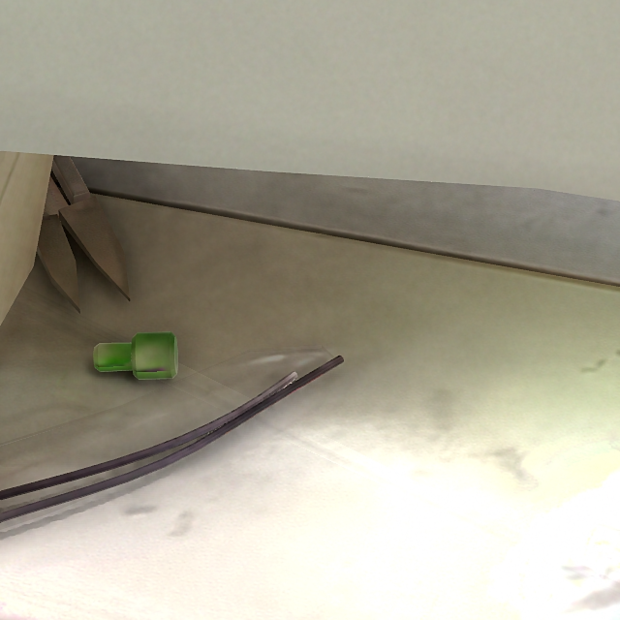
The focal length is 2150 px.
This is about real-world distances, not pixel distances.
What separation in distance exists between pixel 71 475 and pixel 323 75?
172 millimetres

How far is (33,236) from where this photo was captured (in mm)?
633

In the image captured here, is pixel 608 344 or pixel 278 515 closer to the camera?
pixel 278 515

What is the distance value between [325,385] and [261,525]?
5.8 cm

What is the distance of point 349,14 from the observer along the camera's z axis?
448 mm

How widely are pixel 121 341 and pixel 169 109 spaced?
17.2cm

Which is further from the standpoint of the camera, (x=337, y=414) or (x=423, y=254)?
(x=423, y=254)

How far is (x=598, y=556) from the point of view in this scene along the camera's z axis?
22.55 inches

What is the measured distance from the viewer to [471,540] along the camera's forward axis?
0.577m

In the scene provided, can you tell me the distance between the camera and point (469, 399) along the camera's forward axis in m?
0.617

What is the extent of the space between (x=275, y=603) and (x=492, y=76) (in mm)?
173

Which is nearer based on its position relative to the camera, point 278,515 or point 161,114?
point 161,114

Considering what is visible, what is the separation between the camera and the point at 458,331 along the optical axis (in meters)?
0.639

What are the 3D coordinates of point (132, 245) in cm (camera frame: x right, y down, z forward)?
(-5.5, -2.0, 66.8)

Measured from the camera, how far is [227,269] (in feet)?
2.163

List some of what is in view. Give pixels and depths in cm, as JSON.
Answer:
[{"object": "clear plastic bag", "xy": [178, 418], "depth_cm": 60.6}, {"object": "green stepped cylinder", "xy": [151, 347], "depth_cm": 61.2}, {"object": "metal thread snips", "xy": [110, 252], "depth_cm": 65.9}]

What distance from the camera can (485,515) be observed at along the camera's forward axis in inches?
22.97

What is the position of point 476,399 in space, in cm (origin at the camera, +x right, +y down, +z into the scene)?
(4.8, 2.6, 61.7)
